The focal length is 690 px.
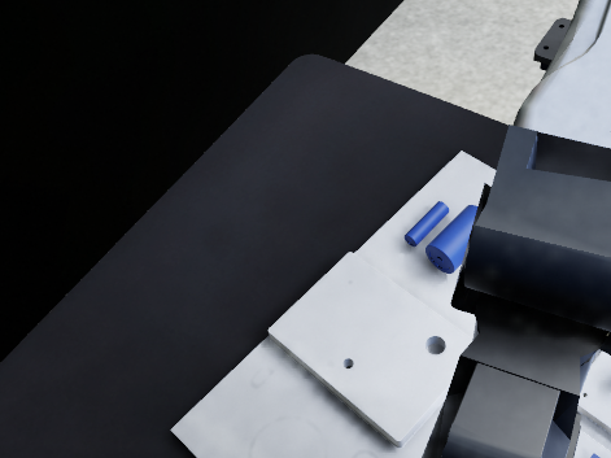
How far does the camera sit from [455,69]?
2008 mm

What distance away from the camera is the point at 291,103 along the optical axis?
2.564ft

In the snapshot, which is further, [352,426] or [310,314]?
[310,314]

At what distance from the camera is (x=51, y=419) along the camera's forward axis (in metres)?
0.600

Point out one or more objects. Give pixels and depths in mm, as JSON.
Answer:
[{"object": "thin blue rod", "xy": [431, 218], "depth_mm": 633}]

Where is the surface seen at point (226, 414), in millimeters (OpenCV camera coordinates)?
(-65, 153, 568)

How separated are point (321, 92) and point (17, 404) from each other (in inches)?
17.36

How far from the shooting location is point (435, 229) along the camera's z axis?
2.109ft

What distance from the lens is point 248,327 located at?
62.2 cm

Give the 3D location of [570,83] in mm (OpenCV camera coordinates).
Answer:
(109, -60, 282)

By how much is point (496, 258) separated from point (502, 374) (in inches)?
1.90

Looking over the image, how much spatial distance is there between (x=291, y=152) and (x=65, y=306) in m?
0.272

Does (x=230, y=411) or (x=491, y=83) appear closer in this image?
(x=230, y=411)

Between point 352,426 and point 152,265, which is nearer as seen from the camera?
point 352,426

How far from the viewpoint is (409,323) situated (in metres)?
0.574

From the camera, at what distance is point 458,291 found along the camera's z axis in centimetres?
31.3

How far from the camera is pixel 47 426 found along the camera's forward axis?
597mm

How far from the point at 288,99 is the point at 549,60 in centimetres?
28.9
